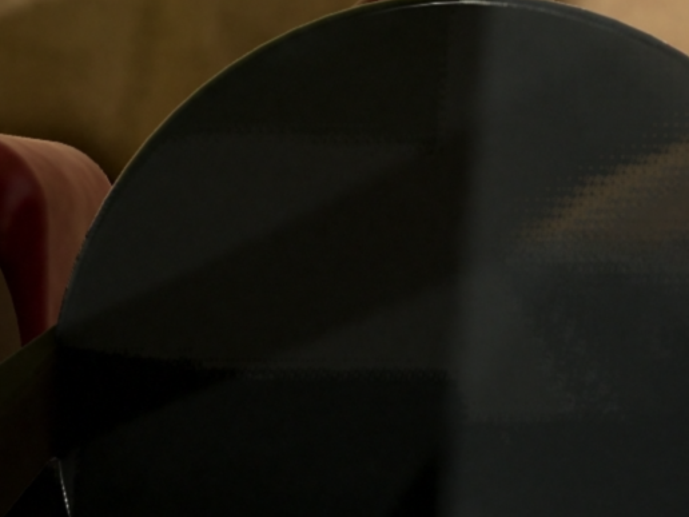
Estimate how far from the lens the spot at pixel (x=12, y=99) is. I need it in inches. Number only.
6.9
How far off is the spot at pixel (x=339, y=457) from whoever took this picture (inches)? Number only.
3.0
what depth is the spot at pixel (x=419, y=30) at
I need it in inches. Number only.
2.8
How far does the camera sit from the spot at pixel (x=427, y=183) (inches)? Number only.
2.9
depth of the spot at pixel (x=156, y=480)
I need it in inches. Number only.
3.0
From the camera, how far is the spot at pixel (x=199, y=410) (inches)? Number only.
3.0
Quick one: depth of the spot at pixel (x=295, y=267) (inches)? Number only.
2.9
